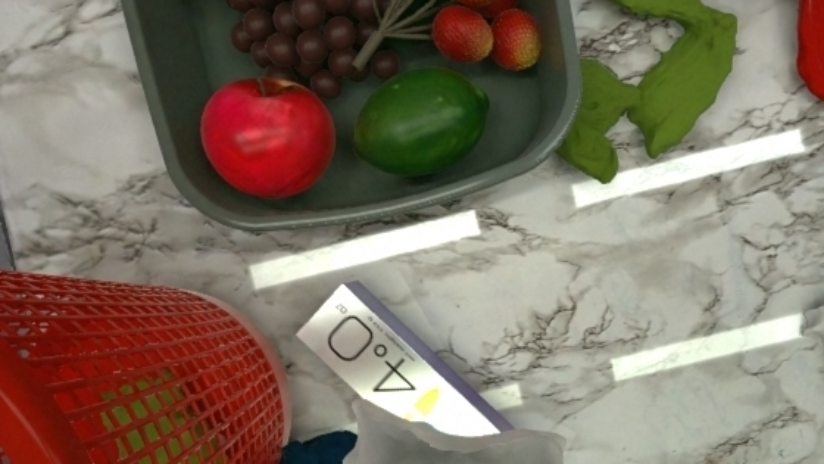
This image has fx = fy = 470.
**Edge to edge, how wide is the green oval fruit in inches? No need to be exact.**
3 inches

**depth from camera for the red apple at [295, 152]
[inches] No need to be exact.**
11 inches

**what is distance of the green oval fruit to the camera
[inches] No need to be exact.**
11 inches

